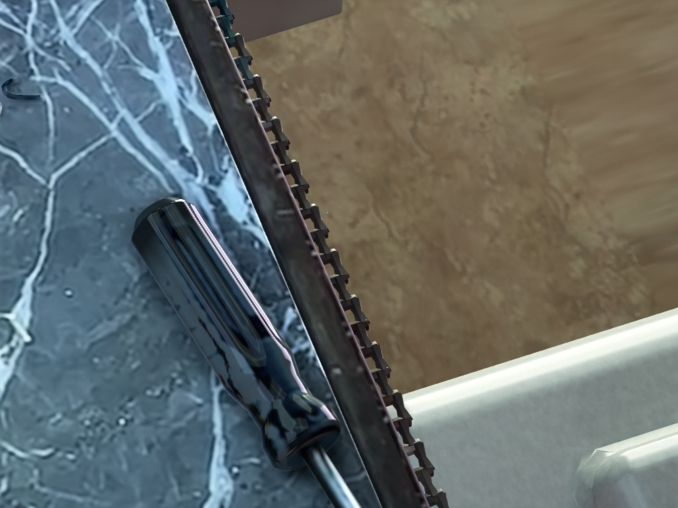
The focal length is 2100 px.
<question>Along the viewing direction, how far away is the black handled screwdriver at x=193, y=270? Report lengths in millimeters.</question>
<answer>552</answer>
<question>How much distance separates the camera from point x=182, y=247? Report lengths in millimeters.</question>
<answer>555</answer>
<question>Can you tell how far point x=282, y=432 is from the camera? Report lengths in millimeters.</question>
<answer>533</answer>
